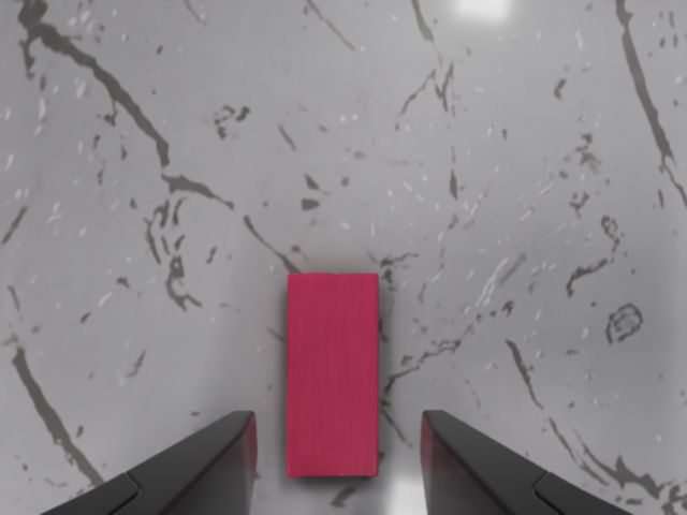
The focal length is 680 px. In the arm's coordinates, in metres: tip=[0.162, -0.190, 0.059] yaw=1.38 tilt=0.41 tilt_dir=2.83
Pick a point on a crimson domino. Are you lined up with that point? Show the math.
Crimson domino: pixel (337, 366)
Going straight down, the gripper lands at: (334, 408)
Offset right in the image ~ 0.001 m
Offset up in the image ~ 0.008 m
Image right, in the arm's axes = (cos(yaw), sin(yaw)) = (cos(1.38), sin(1.38)) = (0.190, 0.982)
Image up, in the arm's axes = (-sin(yaw), cos(yaw)) = (-0.982, 0.190)
Move = offset right * image right + offset up * image up = 0.001 * (0.190, 0.982) + 0.008 * (-0.982, 0.190) = (-0.008, 0.003) m
New position = tip + move = (0.162, -0.190) + (-0.008, 0.003) = (0.154, -0.187) m
Length of the move = sqrt((-0.008)**2 + 0.003**2) = 0.009 m
Lined up (within 0.02 m)? 0.009 < 0.02, so yes
